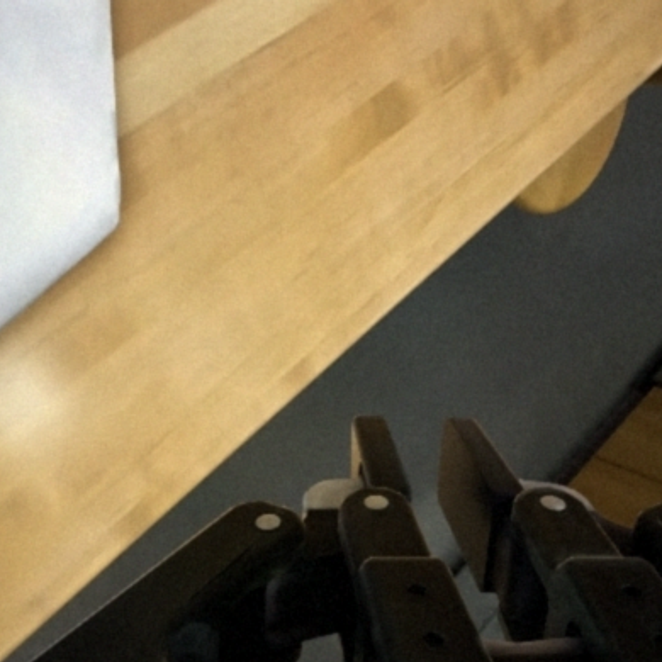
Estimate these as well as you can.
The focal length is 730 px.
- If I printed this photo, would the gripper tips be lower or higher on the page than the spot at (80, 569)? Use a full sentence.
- In the photo, the gripper tips appear higher than the spot at (80, 569).
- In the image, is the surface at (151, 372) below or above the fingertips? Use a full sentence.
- The surface at (151, 372) appears above the fingertips in the image.
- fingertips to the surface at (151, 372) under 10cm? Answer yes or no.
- no
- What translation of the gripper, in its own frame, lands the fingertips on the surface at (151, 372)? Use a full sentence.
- In the end effector's own frame, reaching the surface at (151, 372) takes a move of 9.0cm left, 4.8cm down and 18.8cm forward.
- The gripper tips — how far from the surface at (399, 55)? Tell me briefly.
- Straight-line range from the fingertips to the surface at (399, 55): 30.8cm.
